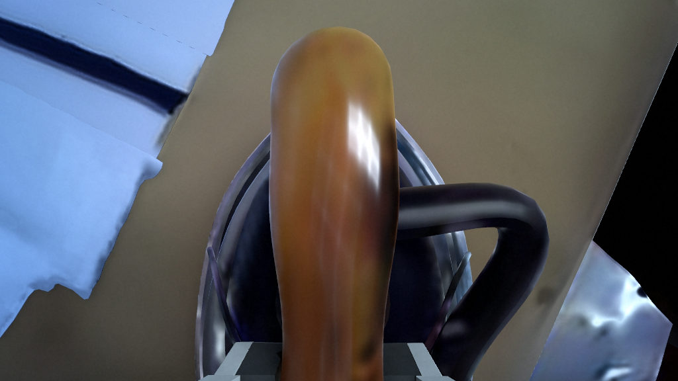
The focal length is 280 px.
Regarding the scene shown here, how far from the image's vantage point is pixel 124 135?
20.8 cm

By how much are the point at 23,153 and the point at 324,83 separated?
270 mm

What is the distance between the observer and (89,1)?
0.681ft

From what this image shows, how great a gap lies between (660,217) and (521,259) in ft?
0.995

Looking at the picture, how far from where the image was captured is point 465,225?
0.275 feet

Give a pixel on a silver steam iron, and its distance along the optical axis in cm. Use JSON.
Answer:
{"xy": [350, 254], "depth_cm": 5.8}

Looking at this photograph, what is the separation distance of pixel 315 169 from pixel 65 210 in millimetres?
245

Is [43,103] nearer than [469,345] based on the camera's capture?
No

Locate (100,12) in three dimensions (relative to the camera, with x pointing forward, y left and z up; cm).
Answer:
(20.8, 17.5, 13.0)

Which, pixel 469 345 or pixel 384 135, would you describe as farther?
pixel 469 345

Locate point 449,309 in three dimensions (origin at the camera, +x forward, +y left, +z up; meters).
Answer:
(0.142, -0.056, -0.060)

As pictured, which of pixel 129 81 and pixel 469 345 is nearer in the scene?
pixel 469 345

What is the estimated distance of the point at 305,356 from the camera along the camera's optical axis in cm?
6.1

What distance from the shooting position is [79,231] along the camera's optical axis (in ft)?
0.679

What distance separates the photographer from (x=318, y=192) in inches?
2.32

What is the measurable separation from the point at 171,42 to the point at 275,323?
21.2 cm

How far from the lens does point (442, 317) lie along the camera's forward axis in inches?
4.52

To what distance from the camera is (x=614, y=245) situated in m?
0.269
